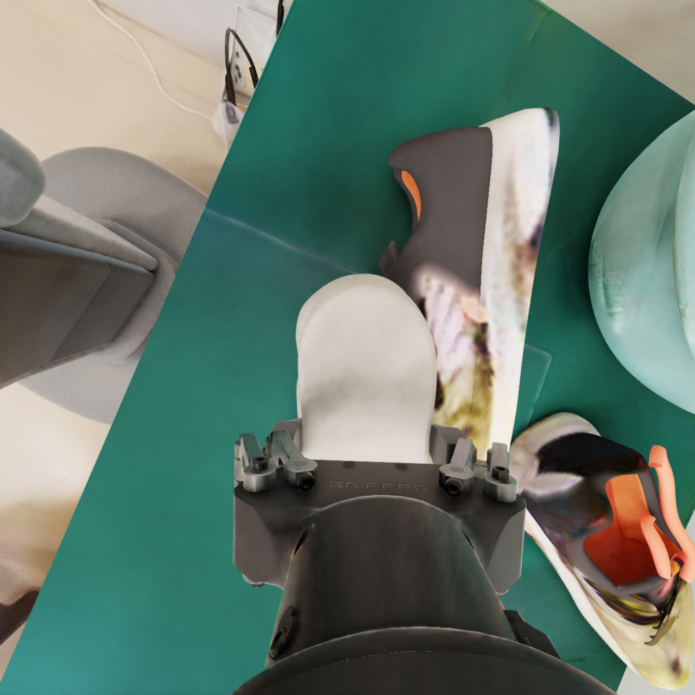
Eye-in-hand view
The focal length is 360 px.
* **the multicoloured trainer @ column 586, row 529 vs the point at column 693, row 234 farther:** the multicoloured trainer @ column 586, row 529
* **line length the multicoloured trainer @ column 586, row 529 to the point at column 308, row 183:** 14.6 inches
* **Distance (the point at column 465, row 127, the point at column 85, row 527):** 16.9 inches
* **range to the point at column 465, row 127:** 9.3 inches
